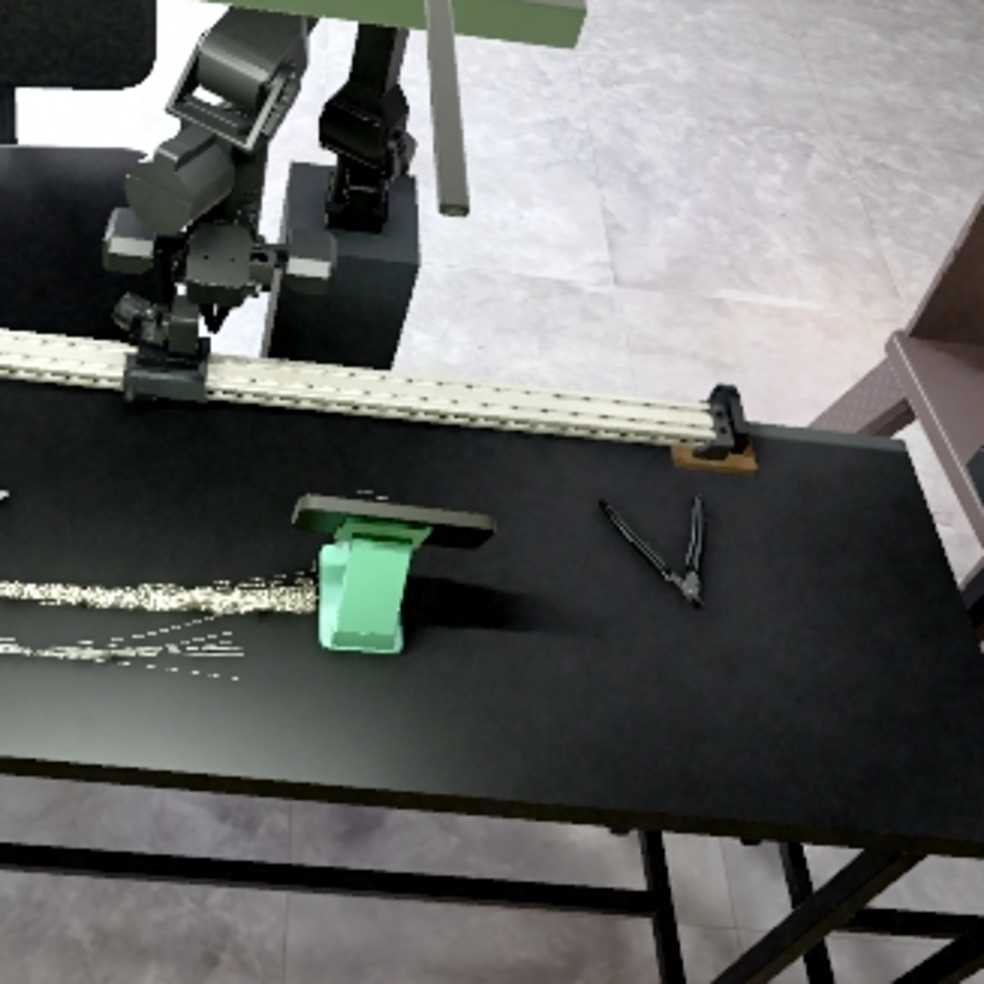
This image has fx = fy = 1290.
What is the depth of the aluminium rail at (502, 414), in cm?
116.9
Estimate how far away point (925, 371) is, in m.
1.791
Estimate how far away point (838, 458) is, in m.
1.214
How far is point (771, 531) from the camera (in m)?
1.144
